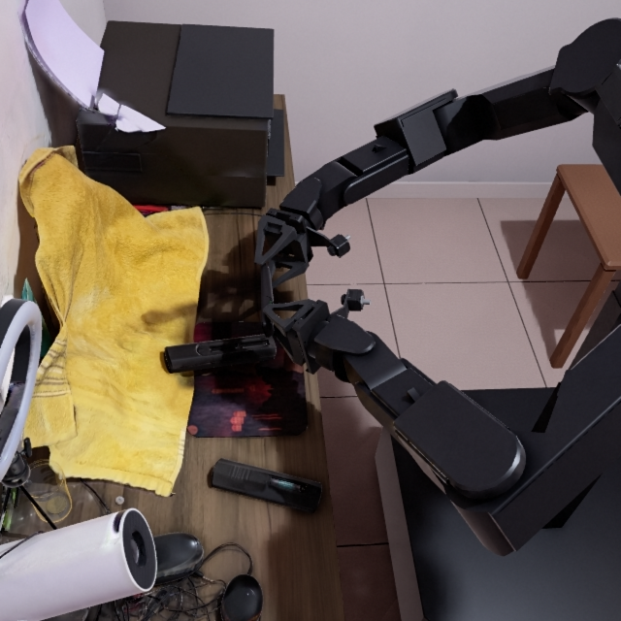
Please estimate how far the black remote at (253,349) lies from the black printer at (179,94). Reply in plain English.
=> The distance separating the black remote at (253,349) and the black printer at (179,94) is roughly 0.52 m.
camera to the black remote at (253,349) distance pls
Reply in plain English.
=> The black remote at (253,349) lies at roughly 1.20 m from the camera.
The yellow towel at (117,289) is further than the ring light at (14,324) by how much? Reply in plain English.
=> From the camera, the yellow towel at (117,289) is more distant than the ring light at (14,324) by 0.49 m.
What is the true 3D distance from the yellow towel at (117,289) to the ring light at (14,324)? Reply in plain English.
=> Going straight from the yellow towel at (117,289) to the ring light at (14,324) covers 0.50 m.
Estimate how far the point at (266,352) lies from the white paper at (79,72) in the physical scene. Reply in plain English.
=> Taking depth into account, the white paper at (79,72) and the point at (266,352) are 0.64 m apart.
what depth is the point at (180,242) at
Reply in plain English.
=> Looking through the camera, the point at (180,242) is about 1.34 m away.
